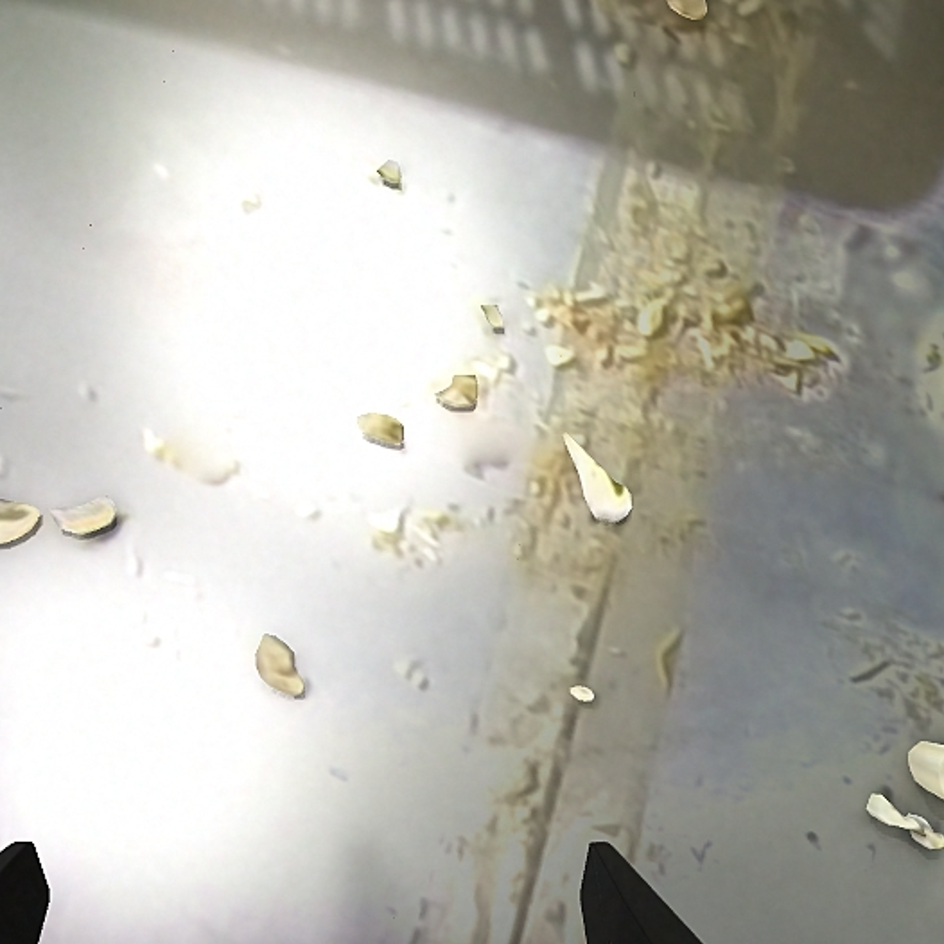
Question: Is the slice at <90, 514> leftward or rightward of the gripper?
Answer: left

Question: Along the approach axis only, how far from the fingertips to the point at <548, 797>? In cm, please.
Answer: about 9.2 cm

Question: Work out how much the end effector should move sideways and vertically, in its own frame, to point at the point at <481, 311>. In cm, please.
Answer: right: 4.9 cm; up: 4.9 cm

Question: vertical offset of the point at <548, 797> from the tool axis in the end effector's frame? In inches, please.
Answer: down: 3.2 in

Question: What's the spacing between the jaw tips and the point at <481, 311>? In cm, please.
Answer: about 22.9 cm

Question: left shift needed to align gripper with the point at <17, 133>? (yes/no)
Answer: yes

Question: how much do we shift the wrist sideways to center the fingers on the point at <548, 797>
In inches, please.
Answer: right: 2.6 in

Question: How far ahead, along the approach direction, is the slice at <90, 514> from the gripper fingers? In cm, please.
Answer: about 15.7 cm

